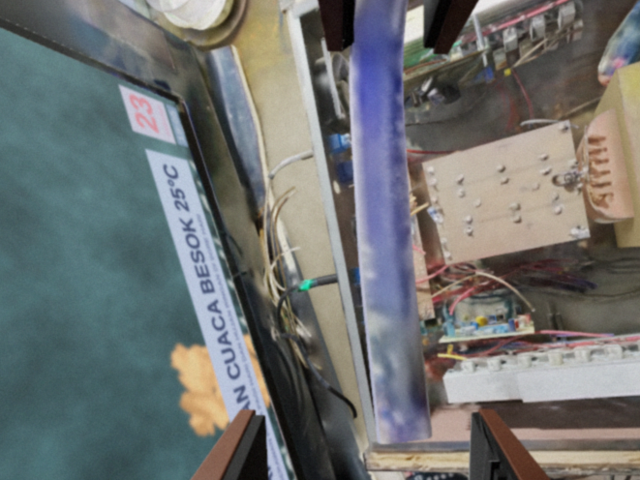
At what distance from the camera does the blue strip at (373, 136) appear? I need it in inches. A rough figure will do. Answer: 4 in.
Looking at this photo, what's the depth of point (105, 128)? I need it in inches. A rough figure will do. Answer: 15 in.
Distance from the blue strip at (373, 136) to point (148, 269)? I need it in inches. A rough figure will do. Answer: 12 in.
